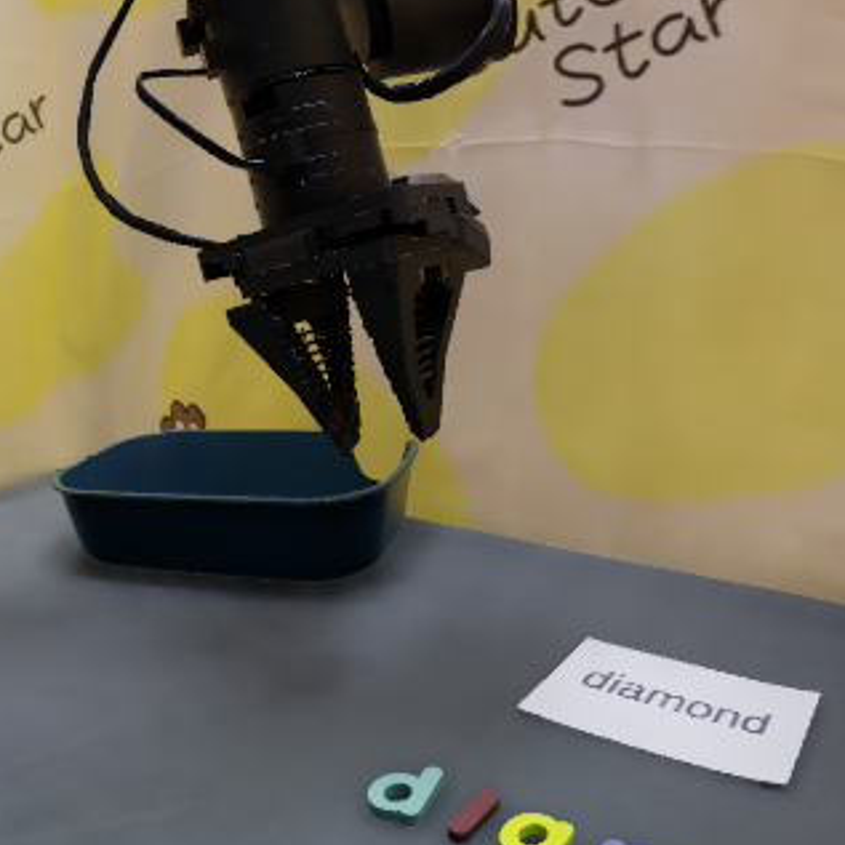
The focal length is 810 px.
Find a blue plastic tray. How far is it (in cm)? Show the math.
Pixel: (179, 521)
Endpoints: (53, 489), (404, 512)
Size in the image = √((404 - 53)² + (512 - 489)²) = 352 px
Actual size ≈ 24.1 cm
Depth = focal length · actual size / size in the image = 810 · 24.1 / 352 = 55.5 cm
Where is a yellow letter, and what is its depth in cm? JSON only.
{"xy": [515, 830], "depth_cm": 28.0}
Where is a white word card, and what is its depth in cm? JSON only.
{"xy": [627, 681], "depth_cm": 37.9}
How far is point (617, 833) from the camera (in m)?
0.281
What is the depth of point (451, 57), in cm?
31.1
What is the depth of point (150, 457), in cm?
66.9
